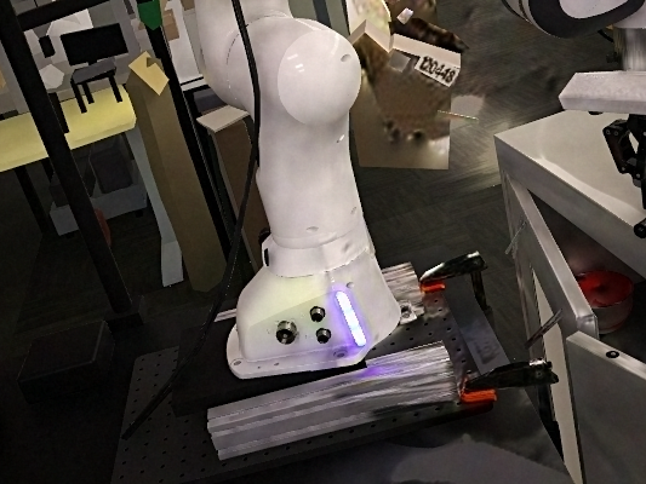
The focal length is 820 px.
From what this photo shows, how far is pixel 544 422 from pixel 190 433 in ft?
1.392

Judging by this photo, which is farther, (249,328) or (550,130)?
(550,130)

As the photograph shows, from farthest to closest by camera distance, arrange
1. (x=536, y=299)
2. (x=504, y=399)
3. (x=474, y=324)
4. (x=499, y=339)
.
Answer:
(x=499, y=339) → (x=536, y=299) → (x=474, y=324) → (x=504, y=399)

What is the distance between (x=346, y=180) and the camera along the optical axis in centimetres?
91.9

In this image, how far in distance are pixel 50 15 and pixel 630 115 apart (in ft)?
2.601

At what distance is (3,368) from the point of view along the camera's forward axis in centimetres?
131.2

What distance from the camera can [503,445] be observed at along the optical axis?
888mm

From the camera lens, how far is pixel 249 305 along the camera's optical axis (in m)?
0.981

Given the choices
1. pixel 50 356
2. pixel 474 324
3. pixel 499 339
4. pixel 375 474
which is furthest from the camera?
pixel 499 339

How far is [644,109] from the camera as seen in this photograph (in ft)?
2.673

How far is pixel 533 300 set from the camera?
4.328ft

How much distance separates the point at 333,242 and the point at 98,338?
1.554ft

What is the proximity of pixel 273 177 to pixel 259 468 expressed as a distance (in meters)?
0.335

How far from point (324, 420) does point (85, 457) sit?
33.0 centimetres

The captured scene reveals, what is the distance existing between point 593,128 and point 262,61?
2.101 feet

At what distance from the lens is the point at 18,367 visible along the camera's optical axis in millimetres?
1303

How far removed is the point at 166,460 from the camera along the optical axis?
0.981 metres

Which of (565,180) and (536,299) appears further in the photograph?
(536,299)

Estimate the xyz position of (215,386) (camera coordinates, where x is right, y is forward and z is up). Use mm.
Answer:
(-129, 978, -173)

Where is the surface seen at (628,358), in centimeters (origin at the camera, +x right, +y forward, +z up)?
(31.4, 85.4, -12.0)

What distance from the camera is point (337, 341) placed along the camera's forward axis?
3.177ft

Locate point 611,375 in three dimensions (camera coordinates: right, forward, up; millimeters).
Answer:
(301, 866, -140)

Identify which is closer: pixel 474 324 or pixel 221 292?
pixel 221 292
